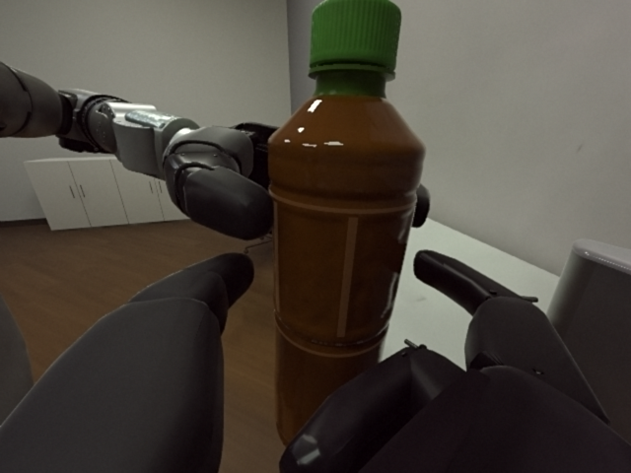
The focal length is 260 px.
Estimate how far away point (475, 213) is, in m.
0.851
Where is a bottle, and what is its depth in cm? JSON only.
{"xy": [323, 210], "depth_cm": 8.4}
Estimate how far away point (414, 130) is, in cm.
110.4
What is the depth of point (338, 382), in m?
0.115
